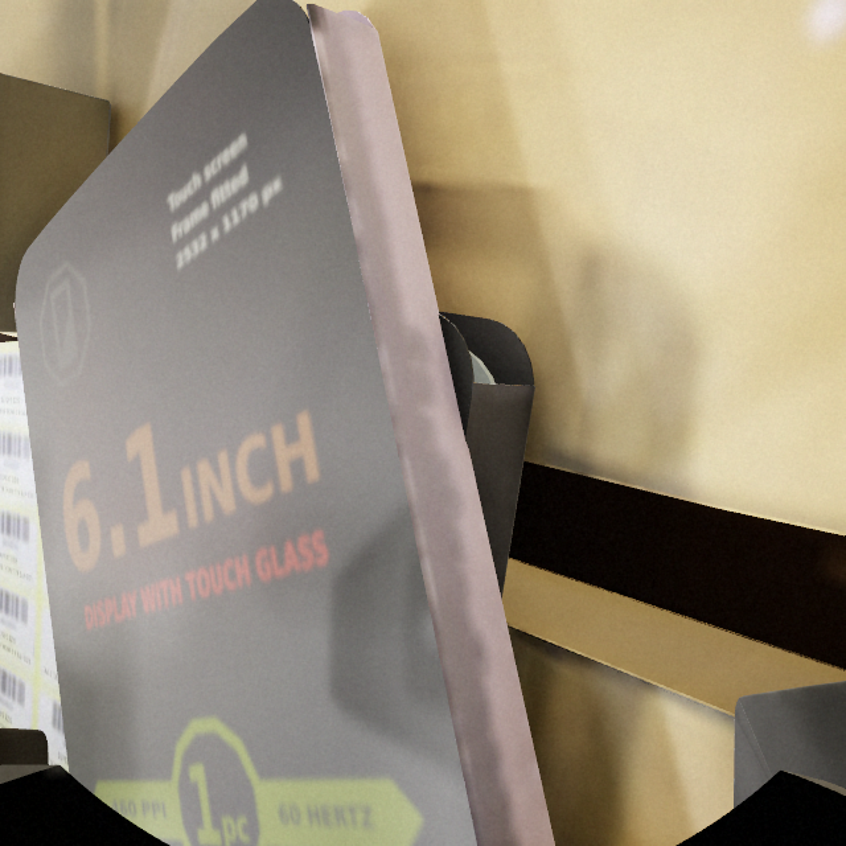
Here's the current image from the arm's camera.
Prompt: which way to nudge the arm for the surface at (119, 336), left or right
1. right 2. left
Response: 2.

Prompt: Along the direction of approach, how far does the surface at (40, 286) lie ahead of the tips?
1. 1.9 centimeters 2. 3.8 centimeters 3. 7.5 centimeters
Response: 3.

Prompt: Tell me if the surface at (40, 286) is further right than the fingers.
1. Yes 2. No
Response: 2.

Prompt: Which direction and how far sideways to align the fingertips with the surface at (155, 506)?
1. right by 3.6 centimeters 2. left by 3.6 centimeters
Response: 2.

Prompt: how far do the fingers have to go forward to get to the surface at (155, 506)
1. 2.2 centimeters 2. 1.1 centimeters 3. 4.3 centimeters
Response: 3.

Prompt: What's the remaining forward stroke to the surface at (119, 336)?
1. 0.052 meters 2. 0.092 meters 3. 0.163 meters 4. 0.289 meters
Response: 1.

